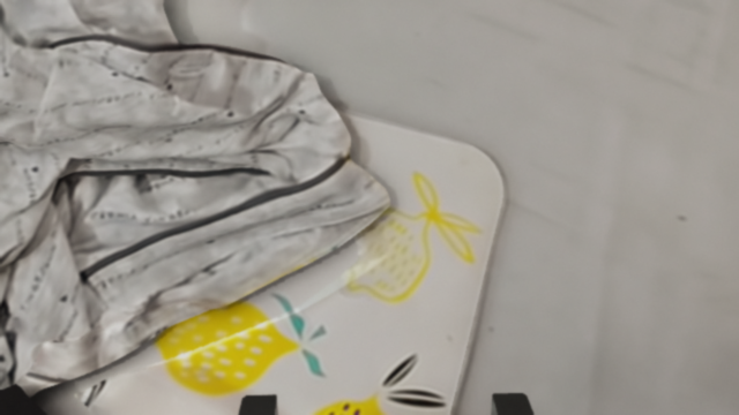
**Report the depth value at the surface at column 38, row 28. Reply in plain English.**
Depth: 371 millimetres.

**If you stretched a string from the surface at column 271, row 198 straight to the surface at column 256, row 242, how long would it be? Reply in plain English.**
Just about 19 millimetres.

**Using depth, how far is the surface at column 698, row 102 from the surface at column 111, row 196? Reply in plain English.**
My estimate is 254 millimetres.

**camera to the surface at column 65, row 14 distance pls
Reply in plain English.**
Depth: 374 millimetres.

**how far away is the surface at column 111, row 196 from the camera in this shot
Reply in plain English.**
It's about 335 millimetres away.

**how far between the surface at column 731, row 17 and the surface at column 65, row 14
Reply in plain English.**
Straight line: 306 millimetres.

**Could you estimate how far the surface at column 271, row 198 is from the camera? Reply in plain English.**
Maybe 335 millimetres.

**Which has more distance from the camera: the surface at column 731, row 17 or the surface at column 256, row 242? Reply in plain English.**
Looks like the surface at column 731, row 17.

